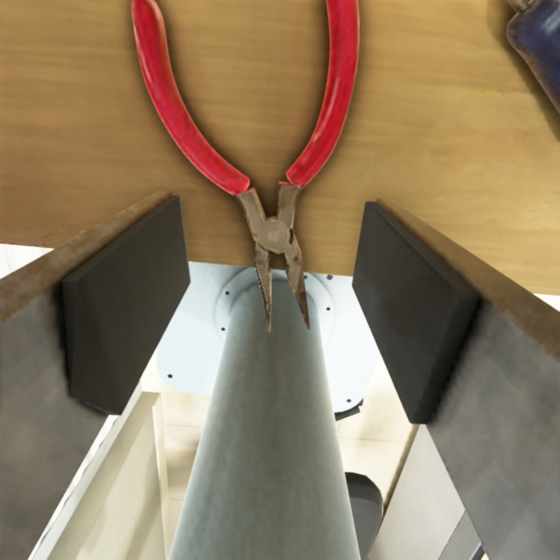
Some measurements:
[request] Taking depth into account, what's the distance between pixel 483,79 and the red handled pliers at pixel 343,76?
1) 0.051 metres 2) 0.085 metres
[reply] 1) 0.051 metres
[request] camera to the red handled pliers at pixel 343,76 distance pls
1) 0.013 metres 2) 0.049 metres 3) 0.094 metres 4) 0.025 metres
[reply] 3) 0.094 metres
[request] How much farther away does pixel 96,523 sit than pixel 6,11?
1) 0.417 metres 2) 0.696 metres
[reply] 2) 0.696 metres
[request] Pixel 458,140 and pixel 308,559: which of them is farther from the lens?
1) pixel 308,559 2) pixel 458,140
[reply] 1) pixel 308,559
